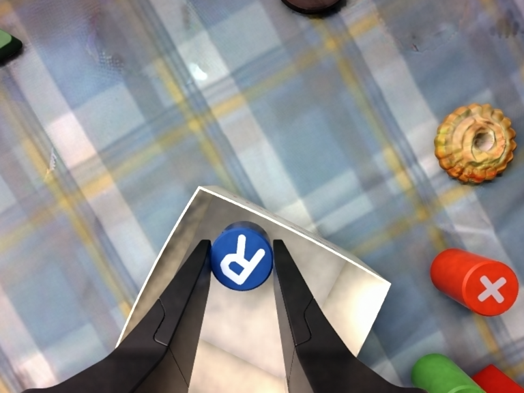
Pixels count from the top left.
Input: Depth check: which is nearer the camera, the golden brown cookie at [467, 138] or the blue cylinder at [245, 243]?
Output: the blue cylinder
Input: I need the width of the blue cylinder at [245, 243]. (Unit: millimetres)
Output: around 27 millimeters
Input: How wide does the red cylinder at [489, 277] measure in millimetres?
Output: around 27 millimeters
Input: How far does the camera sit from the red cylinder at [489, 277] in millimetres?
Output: around 146 millimeters
